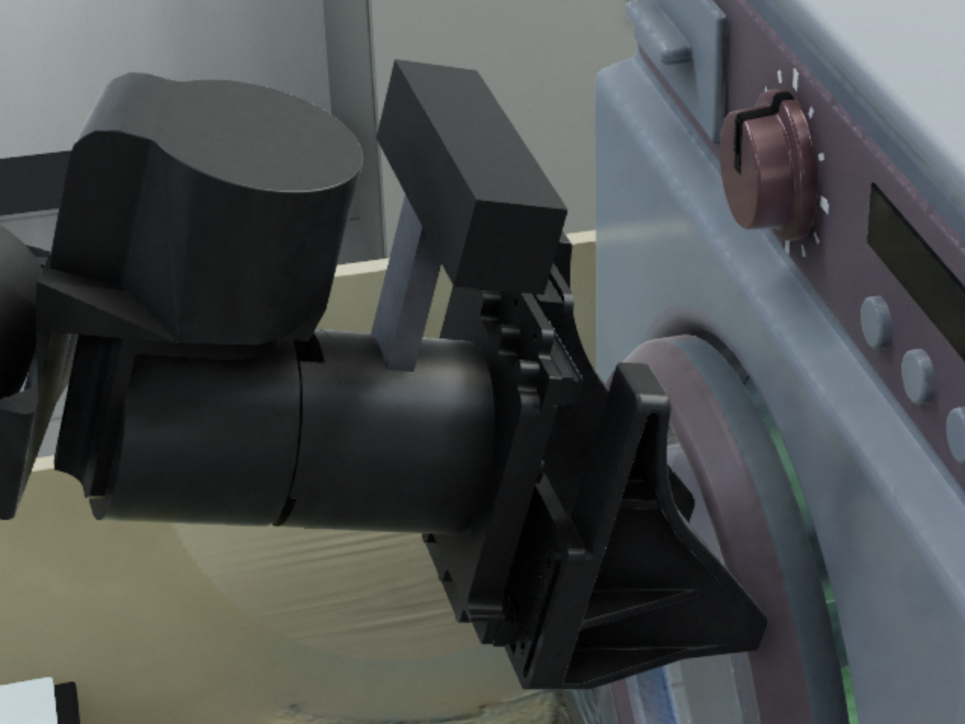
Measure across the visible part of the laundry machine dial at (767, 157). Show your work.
True size: about 4.6 cm
Edges: (761, 94), (775, 233)
Size in the image = sqrt((775 - 761)^2 + (233 - 94)^2) = 140 px
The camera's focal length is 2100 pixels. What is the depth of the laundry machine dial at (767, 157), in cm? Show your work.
Depth = focal length * true size / size in the image = 2100 * 4.6 / 140 = 69.0 cm
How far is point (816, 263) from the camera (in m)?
0.678
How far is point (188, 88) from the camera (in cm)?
54.9
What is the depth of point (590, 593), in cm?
59.1
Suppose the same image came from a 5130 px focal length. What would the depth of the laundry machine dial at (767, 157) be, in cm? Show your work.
Depth = focal length * true size / size in the image = 5130 * 4.6 / 140 = 168.6 cm
